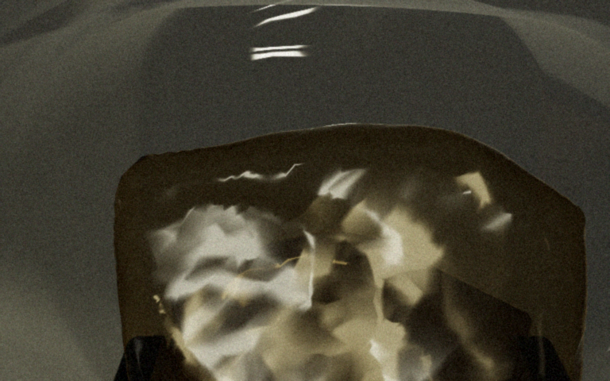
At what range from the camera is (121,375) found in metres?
0.112

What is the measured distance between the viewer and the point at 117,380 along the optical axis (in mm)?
111
